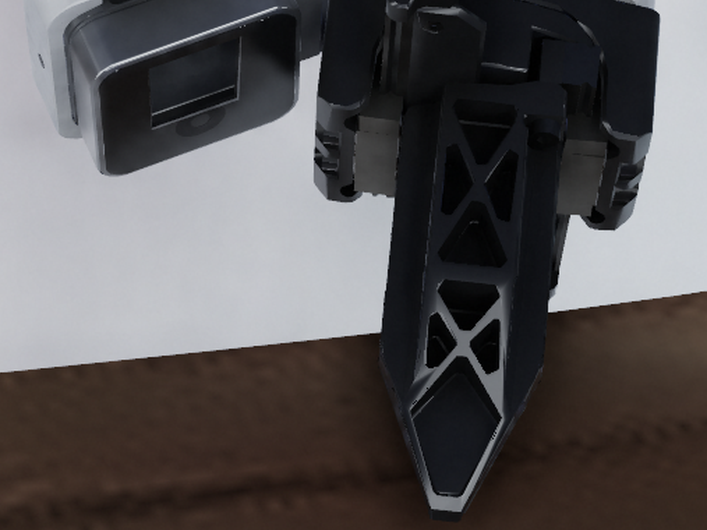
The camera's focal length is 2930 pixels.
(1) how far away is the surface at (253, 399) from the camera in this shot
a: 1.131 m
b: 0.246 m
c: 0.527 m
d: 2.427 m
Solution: c
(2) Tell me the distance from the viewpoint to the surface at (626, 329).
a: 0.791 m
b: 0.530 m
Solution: b
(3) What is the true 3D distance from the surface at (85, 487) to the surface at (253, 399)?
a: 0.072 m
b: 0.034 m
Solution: b
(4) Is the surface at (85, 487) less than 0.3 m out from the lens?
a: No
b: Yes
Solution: a
